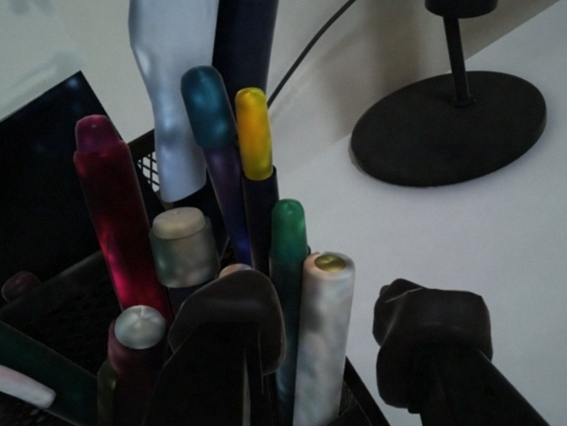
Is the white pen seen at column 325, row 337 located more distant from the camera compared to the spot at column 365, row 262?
no

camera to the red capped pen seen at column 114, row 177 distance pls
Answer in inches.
roughly 3.4 in

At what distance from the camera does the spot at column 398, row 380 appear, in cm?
roughly 7.9 cm

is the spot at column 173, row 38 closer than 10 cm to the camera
yes

